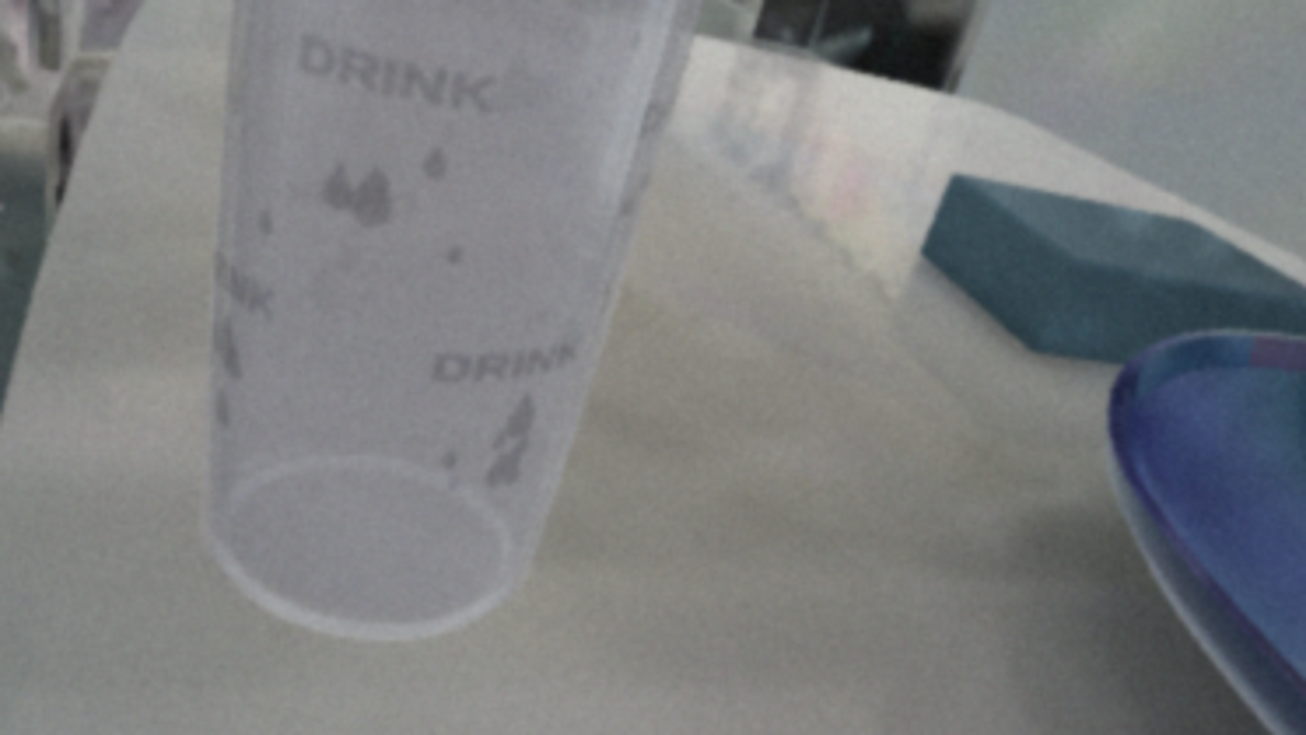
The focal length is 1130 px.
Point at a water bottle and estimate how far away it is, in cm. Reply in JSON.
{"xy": [505, 64], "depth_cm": 14.7}
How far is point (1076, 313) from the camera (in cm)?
42.1
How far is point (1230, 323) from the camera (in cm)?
44.2
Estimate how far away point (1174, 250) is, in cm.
46.4
